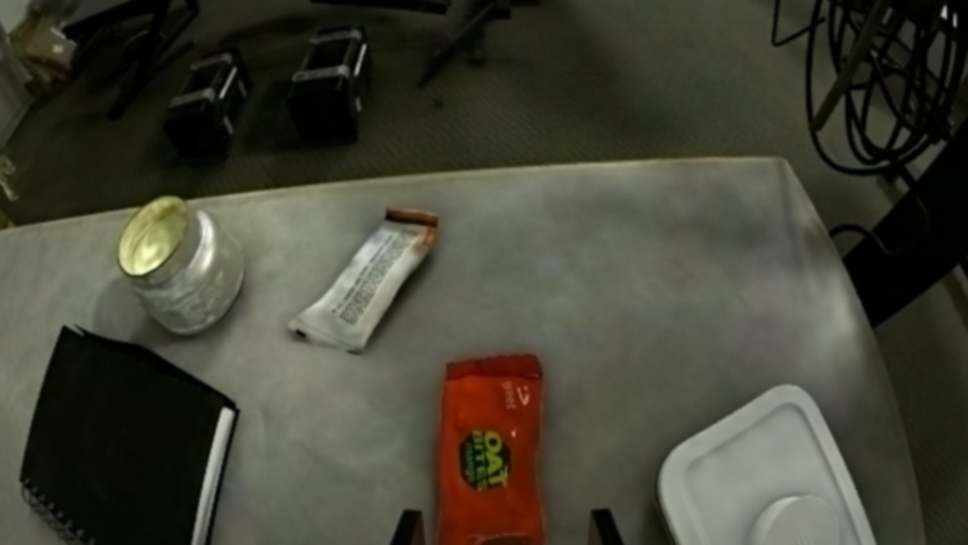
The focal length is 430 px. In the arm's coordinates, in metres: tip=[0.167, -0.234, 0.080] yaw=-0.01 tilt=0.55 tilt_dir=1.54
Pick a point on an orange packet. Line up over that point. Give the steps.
Orange packet: at (473, 460)
Spot straight below the gripper: (504, 518)
Offset right in the picture ≈ -0.014 m
Offset up in the picture ≈ 0.028 m
Picture right, in the arm's axes = (cos(yaw), sin(yaw)) = (cos(-0.01), sin(-0.01)) = (1.000, -0.010)
Picture up, in the arm's axes = (-sin(yaw), cos(yaw)) = (0.010, 1.000)
Move = offset right × picture right + offset up × picture up = -0.014 × (1.000, -0.010) + 0.028 × (0.010, 1.000) = (-0.014, 0.028) m
Target = tip + move = (0.167, -0.234) + (-0.014, 0.028) = (0.153, -0.206) m
Length of the move = √((-0.014)² + 0.028²) = 0.031 m
Lined up before moving (within 0.02 m)? 0.031 ≥ 0.02, so no
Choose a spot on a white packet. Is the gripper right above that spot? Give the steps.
White packet: at (380, 270)
Spot straight below the gripper: (504, 518)
Offset right in the picture ≈ -0.072 m
Offset up in the picture ≈ 0.132 m
Picture right, in the arm's axes = (cos(yaw), sin(yaw)) = (cos(-0.01), sin(-0.01)) = (1.000, -0.010)
Picture up, in the arm's axes = (-sin(yaw), cos(yaw)) = (0.010, 1.000)
Move = offset right × picture right + offset up × picture up = -0.072 × (1.000, -0.010) + 0.132 × (0.010, 1.000) = (-0.071, 0.133) m
Target = tip + move = (0.167, -0.234) + (-0.071, 0.133) = (0.096, -0.101) m
Length of the move = √((-0.071)² + 0.133²) = 0.151 m
Lined up (within 0.02 m)? 0.151 ≥ 0.02, so no
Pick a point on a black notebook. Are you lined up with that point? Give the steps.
Black notebook: at (159, 462)
Spot straight below the gripper: (504, 518)
Offset right in the picture ≈ -0.190 m
Offset up in the picture ≈ -0.002 m
Picture right, in the arm's axes = (cos(yaw), sin(yaw)) = (cos(-0.01), sin(-0.01)) = (1.000, -0.010)
Picture up, in the arm's axes = (-sin(yaw), cos(yaw)) = (0.010, 1.000)
Move = offset right × picture right + offset up × picture up = -0.190 × (1.000, -0.010) + (-0.002) × (0.010, 1.000) = (-0.190, 0.000) m
Target = tip + move = (0.167, -0.234) + (-0.190, 0.000) = (-0.023, -0.234) m
Length of the move = √((-0.190)² + 0.000²) = 0.190 m
Lined up (within 0.02 m)? 0.190 ≥ 0.02, so no
